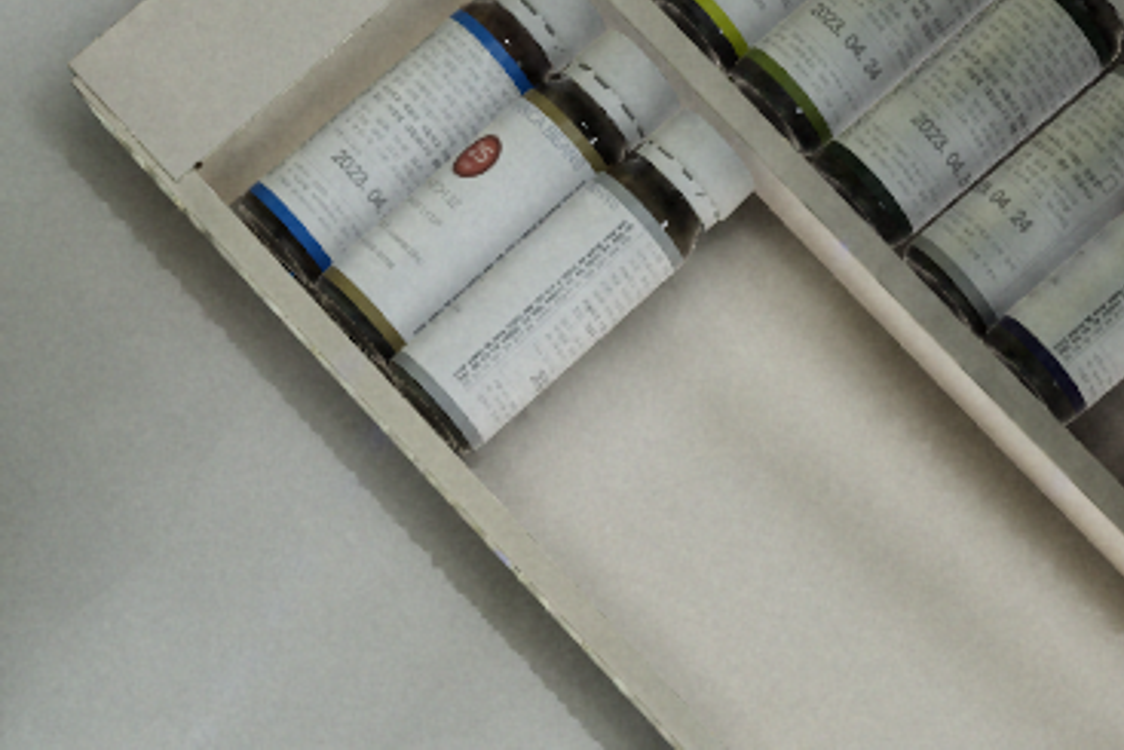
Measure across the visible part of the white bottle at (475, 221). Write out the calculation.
Physical span ~ 2.1 cm
Edges: (433, 174), (504, 254)
Span in pixels = sqrt((504 - 433)**2 + (254 - 174)**2) = 107 px
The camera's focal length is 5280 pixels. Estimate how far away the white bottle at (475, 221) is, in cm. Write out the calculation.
Distance = focal length * physical span / span in pixels = 5280 * 2.1 / 107 = 103.6 cm
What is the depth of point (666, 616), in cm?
101.5
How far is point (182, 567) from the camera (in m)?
1.029
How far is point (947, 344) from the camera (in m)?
1.006
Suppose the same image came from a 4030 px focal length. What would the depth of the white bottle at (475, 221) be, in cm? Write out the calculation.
Distance = focal length * physical span / span in pixels = 4030 * 2.1 / 107 = 79.1 cm
